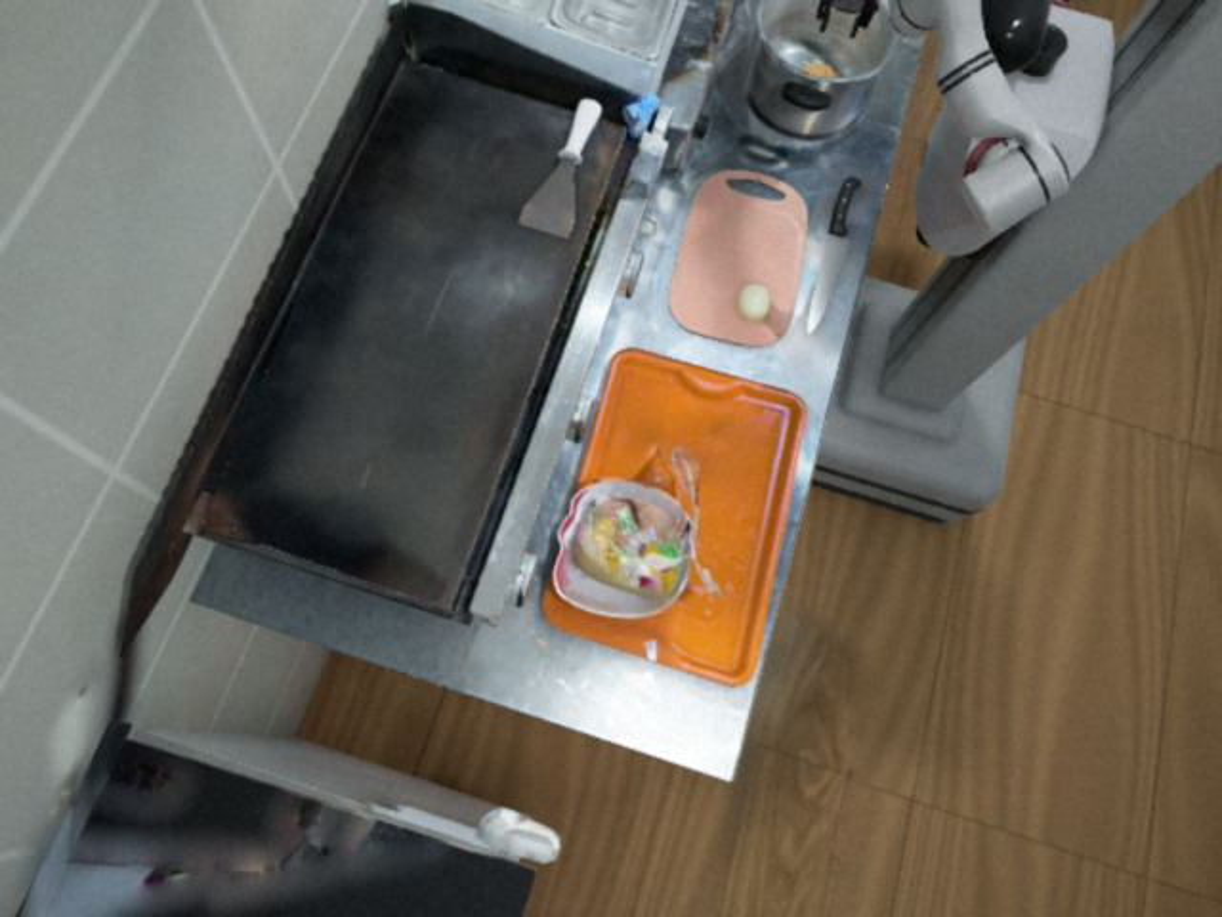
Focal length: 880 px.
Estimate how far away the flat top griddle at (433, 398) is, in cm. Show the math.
Physical span: about 44.7 cm
Endpoints: (252, 320), (559, 453)
Span in the image = sqrt((559 - 252)^2 + (453 - 320)^2) = 335 px
Distance from the camera = focal length * physical span / span in the image = 880 * 44.7 / 335 = 117.4 cm
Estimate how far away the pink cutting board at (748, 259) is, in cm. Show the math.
Physical span: about 21.9 cm
Endpoints: (680, 244), (801, 271)
Span in the image = sqrt((801 - 680)^2 + (271 - 244)^2) = 124 px
Distance from the camera = focal length * physical span / span in the image = 880 * 21.9 / 124 = 155.4 cm
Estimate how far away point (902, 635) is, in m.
2.210
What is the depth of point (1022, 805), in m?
2.097
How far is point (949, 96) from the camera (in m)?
1.096
